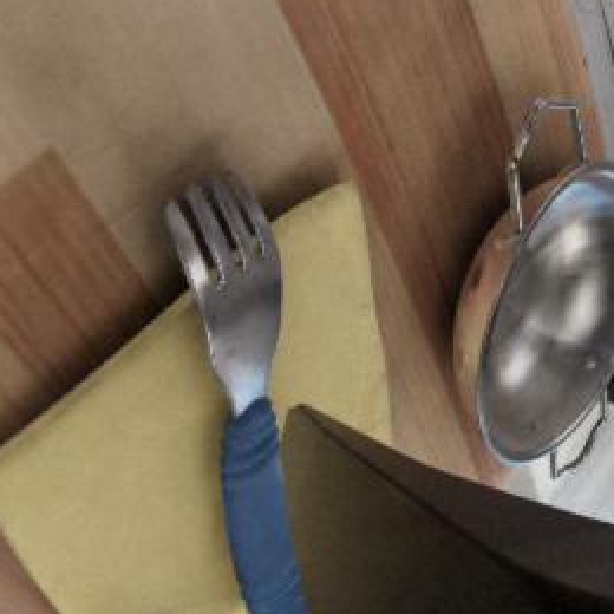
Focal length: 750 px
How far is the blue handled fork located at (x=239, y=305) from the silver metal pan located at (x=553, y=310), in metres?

The silver metal pan located at (x=553, y=310) lies at a distance from the blue handled fork located at (x=239, y=305) of about 0.152 m.

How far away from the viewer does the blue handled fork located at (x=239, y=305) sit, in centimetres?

The camera sees the blue handled fork located at (x=239, y=305) at a depth of 14.9 cm.

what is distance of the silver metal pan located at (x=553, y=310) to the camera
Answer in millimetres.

The silver metal pan located at (x=553, y=310) is at a depth of 262 mm.

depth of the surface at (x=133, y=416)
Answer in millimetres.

The depth of the surface at (x=133, y=416) is 154 mm.

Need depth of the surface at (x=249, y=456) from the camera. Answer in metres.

The surface at (x=249, y=456) sits 0.167 m from the camera.

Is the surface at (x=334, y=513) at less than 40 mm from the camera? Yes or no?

no

